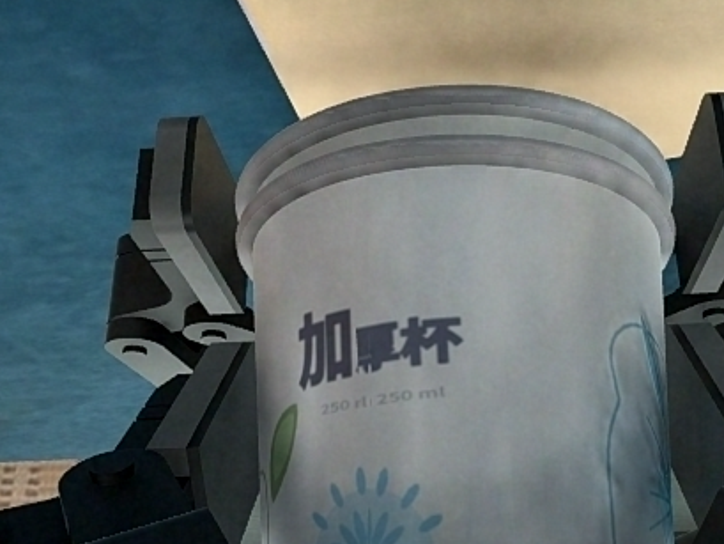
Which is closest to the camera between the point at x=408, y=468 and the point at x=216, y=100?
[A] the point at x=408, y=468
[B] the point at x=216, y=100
A

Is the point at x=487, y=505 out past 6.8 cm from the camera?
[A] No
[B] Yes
B

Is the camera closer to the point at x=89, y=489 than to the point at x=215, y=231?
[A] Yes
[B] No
A

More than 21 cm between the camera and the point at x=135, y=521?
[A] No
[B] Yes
A

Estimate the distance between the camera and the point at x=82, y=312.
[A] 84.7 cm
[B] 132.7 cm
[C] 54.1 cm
C

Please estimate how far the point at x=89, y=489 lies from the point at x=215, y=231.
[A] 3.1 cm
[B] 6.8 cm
B

